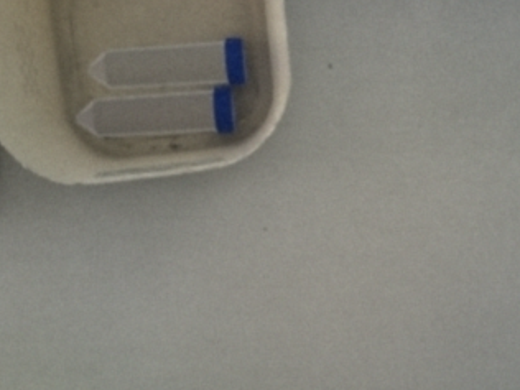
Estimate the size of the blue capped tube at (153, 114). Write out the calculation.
Actual size ~ 10.1 cm
Edge pixels: (75, 121), (213, 110)
Size in pixels = sqrt((213 - 75)**2 + (121 - 110)**2) = 138 px
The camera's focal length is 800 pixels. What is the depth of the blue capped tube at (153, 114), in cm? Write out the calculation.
Depth = focal length * actual size / size in pixels = 800 * 10.1 / 138 = 58.6 cm
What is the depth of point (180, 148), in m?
0.606
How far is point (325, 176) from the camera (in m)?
0.626
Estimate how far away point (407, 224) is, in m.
0.634
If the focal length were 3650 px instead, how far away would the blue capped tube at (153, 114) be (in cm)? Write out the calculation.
Depth = focal length * actual size / size in pixels = 3650 * 10.1 / 138 = 267.1 cm
